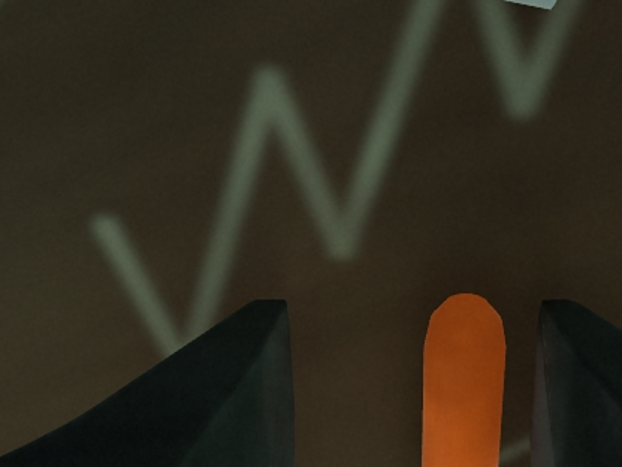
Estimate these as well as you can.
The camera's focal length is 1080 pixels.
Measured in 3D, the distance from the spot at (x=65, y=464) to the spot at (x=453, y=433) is 4.5 cm.
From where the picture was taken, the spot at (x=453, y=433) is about 8.7 cm away.
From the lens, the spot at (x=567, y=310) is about 8.0 cm away.
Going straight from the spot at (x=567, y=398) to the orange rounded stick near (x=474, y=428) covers 1.7 cm.
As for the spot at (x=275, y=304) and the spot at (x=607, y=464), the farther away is the spot at (x=275, y=304).
